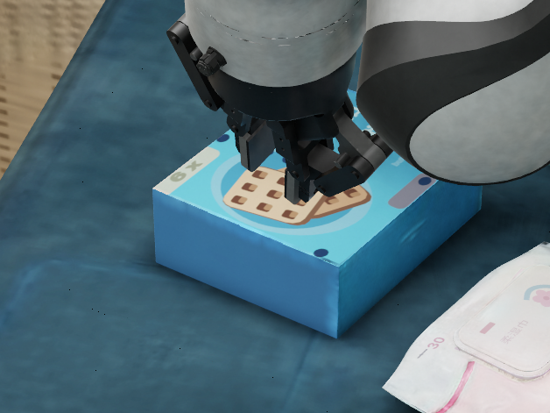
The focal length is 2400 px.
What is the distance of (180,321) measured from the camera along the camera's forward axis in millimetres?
1401

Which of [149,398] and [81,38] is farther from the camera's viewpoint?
[81,38]

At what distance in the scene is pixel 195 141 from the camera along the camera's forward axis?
1.560 m

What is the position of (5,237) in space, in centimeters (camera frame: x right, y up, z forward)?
(-16.5, -1.9, 147.4)

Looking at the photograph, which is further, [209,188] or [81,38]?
[81,38]

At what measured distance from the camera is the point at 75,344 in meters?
1.384

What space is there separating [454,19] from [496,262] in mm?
501

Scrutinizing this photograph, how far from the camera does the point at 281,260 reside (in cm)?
138.0

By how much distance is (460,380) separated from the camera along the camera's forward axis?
4.323ft

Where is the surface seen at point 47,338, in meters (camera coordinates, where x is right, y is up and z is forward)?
(-0.132, -0.077, 1.389)

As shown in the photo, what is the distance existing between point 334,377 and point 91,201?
0.233 m

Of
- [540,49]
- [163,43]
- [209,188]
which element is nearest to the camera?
[540,49]

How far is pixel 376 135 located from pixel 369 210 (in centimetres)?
21.4

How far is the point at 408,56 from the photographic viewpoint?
962mm

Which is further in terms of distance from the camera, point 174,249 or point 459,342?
point 174,249

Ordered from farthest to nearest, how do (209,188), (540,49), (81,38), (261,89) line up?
(81,38)
(209,188)
(261,89)
(540,49)

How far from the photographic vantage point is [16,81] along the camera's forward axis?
248.1cm

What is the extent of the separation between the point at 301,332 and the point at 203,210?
91mm

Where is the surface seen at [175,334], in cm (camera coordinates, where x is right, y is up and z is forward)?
(-5.8, -7.4, 139.1)

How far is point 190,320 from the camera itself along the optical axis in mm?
1402

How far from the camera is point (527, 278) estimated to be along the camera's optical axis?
1374 mm

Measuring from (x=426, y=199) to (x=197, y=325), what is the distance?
15.6cm

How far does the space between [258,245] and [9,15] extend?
111.0cm
